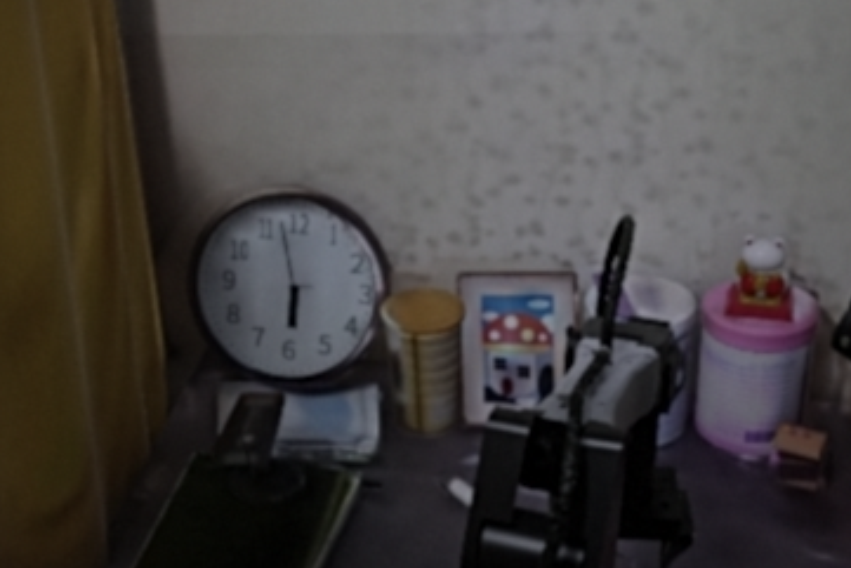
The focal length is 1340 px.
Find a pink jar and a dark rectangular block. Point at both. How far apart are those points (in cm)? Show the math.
Pink jar: at (776, 392), depth ≈ 156.4 cm
Dark rectangular block: at (253, 444), depth ≈ 157.0 cm
Difference across the image ≈ 61.3 cm
Depth difference = 157.0 - 156.4 = 0.6 cm
Total distance = √(difference across the image² + depth difference²) = √(61.3² + 0.6²) = 61.3 cm
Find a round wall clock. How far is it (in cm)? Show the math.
Pixel: (309, 251)
Edge pixels: (186, 279), (391, 286)
Apparent size = √((391 - 186)² + (286 - 279)²) = 205 px
Real size ≈ 27.6 cm
Depth = focal length × real size / apparent size = 1340 × 27.6 / 205 = 180.4 cm
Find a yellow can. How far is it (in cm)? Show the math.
Pixel: (430, 380)
Edge pixels: (391, 380), (459, 380)
Apparent size = 459 - 391 = 68 px
Real size ≈ 8.3 cm
Depth = focal length × real size / apparent size = 1340 × 8.3 / 68 = 163.6 cm
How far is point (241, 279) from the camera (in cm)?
177.7
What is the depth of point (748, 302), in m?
1.543
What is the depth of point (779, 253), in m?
1.517
